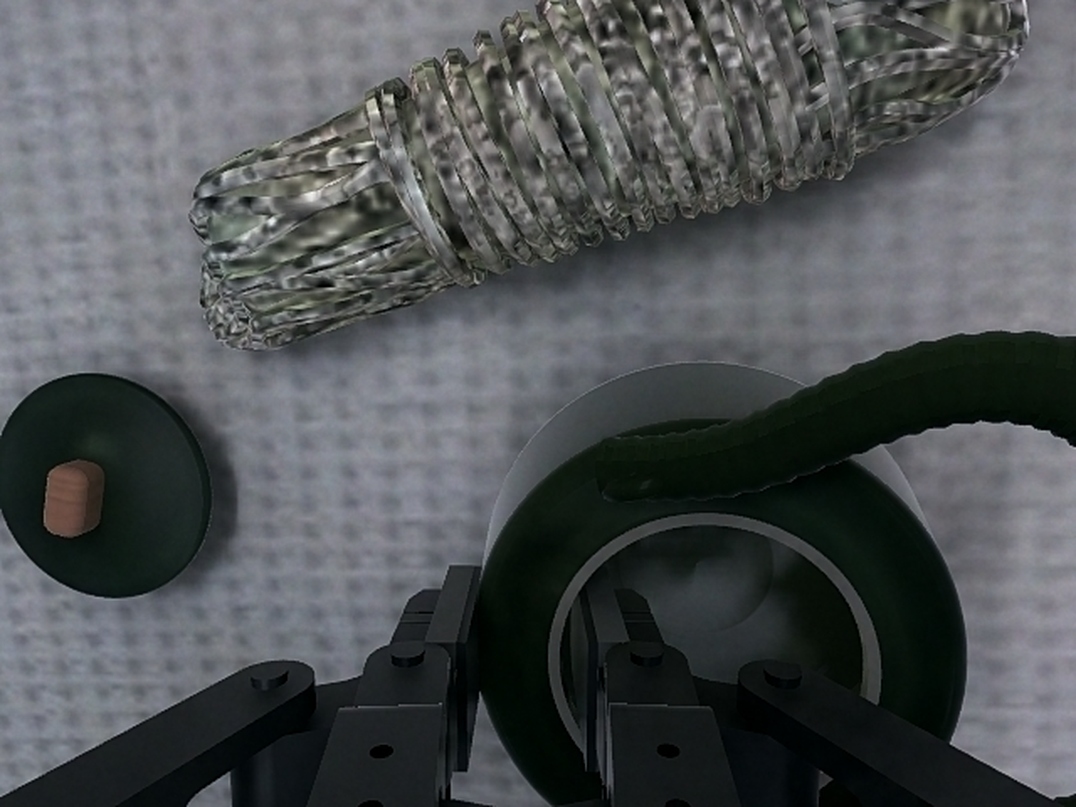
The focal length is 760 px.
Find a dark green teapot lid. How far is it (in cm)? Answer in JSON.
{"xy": [79, 505], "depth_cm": 18.6}
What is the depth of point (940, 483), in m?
0.185
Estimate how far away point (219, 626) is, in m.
0.217
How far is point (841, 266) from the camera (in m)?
0.180
